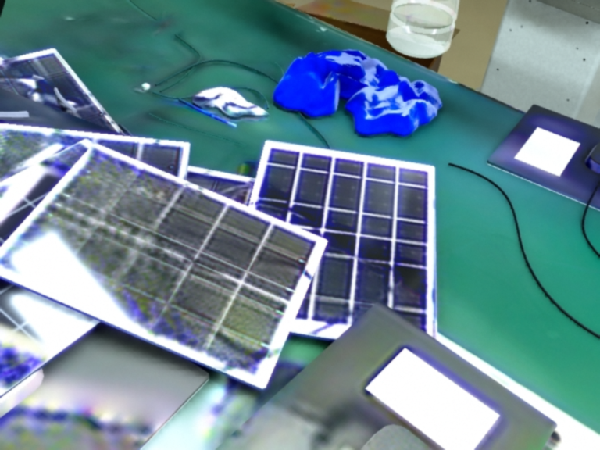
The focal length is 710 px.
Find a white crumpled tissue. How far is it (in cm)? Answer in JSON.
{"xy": [208, 96], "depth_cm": 82.7}
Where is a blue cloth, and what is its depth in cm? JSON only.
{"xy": [367, 96], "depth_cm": 83.6}
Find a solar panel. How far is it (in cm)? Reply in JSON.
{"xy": [258, 277], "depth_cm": 59.3}
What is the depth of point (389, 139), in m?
0.814
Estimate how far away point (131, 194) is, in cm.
62.1
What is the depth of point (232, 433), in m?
0.490
